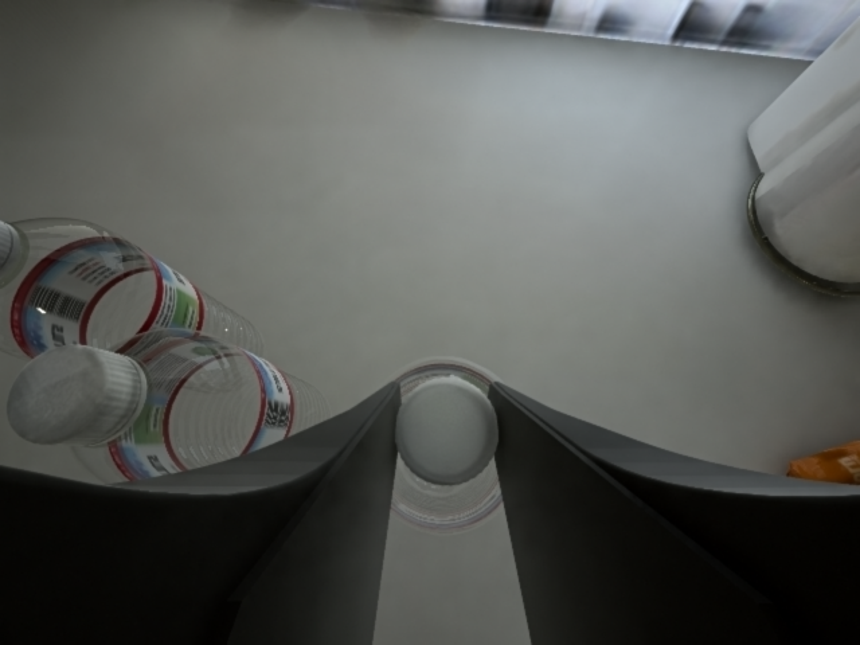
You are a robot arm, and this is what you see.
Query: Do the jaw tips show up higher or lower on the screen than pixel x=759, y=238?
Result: lower
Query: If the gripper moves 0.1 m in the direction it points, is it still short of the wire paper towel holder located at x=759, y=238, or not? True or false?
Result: true
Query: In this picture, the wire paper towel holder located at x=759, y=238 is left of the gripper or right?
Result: right
